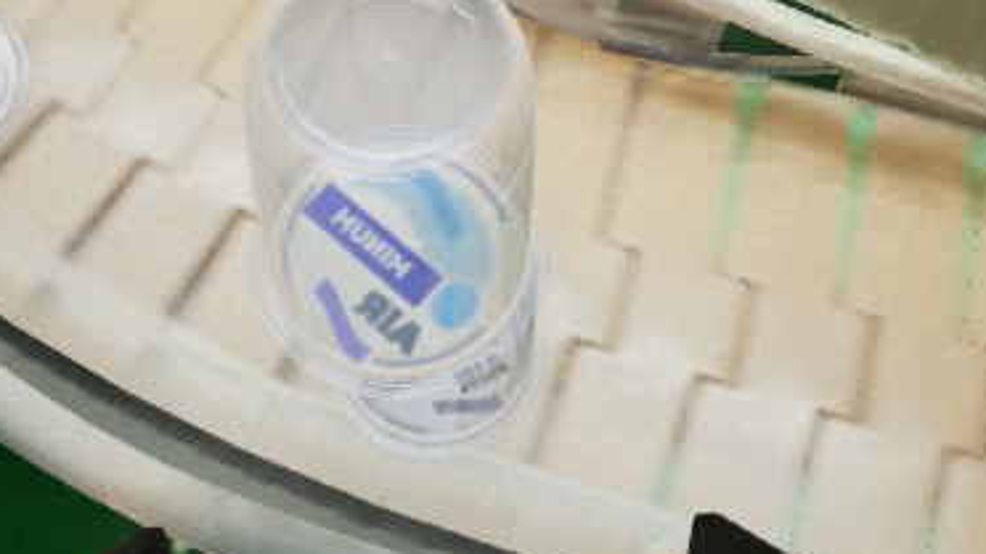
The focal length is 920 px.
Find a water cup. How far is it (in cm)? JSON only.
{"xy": [393, 75], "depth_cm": 14.2}
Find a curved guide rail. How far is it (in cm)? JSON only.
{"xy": [94, 459], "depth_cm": 22.5}
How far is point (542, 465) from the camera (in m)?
0.28
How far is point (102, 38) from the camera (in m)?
0.32
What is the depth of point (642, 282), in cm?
29.3
